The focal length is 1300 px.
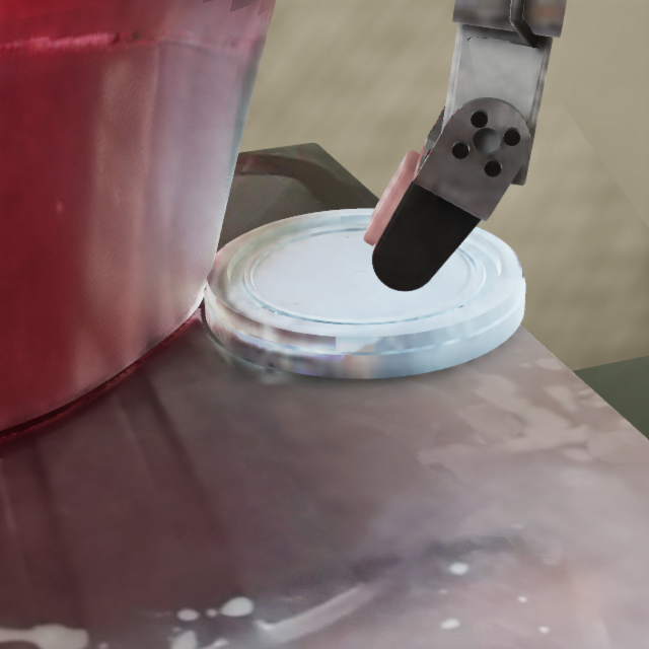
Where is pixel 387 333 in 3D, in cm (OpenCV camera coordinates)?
(2.8, 0.4, 56.6)

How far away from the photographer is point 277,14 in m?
1.973

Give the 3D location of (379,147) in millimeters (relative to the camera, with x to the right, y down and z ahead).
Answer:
(90, -289, 2122)

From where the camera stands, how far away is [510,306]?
1.970ft

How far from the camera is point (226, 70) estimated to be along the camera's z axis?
530 millimetres

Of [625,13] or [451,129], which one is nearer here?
[451,129]

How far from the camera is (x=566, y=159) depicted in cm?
225.1

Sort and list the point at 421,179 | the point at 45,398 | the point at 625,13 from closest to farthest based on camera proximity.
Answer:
the point at 421,179, the point at 45,398, the point at 625,13

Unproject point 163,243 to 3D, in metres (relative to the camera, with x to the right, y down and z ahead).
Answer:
(-0.068, -0.034, 0.550)

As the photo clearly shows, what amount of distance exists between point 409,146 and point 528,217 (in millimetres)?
277

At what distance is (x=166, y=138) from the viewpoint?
0.506 meters

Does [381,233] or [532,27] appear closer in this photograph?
[532,27]

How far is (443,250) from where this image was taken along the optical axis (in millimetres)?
307

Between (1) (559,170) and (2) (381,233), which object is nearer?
(2) (381,233)

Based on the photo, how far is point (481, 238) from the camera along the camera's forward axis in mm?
657

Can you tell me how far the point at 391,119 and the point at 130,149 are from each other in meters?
1.654

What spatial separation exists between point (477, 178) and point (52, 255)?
233 mm

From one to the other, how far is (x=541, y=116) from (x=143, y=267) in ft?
5.727

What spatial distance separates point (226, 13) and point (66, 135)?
0.293 feet

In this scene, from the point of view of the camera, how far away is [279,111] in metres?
2.038

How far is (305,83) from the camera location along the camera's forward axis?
2.034m

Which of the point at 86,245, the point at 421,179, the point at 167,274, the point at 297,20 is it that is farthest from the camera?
the point at 297,20

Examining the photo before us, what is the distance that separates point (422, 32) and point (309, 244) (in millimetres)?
1468
